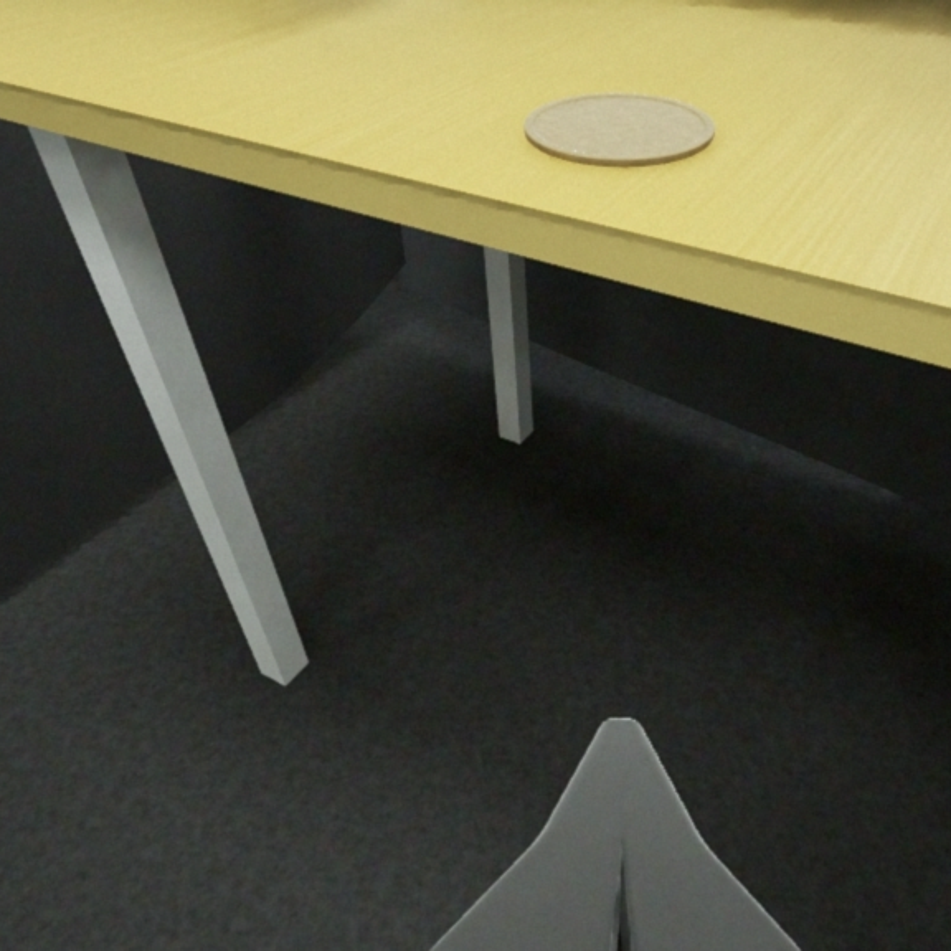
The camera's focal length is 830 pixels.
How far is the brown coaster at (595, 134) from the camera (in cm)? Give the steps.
Physical size ≈ 9.0 cm
Edges: (523, 129), (714, 129)
Apparent size = 714 - 523 = 191 px
Depth = focal length × physical size / apparent size = 830 × 9.0 / 191 = 39.1 cm
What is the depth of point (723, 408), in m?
1.352
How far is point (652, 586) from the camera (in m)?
1.146
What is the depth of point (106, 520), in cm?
123.8
